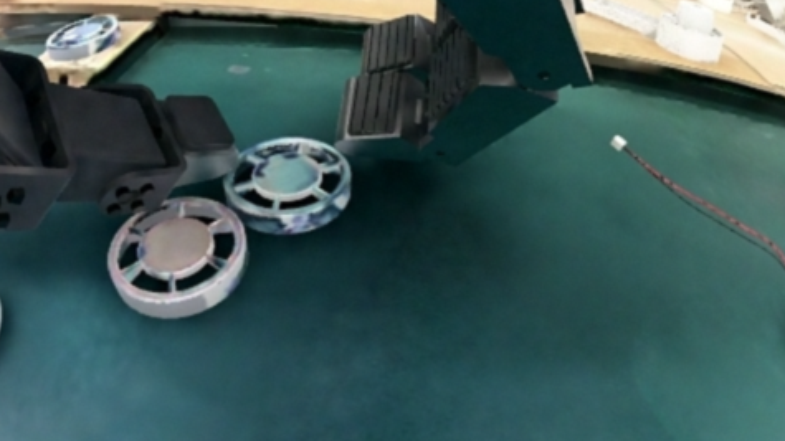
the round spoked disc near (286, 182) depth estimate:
15 centimetres
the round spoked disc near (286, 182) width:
4 centimetres
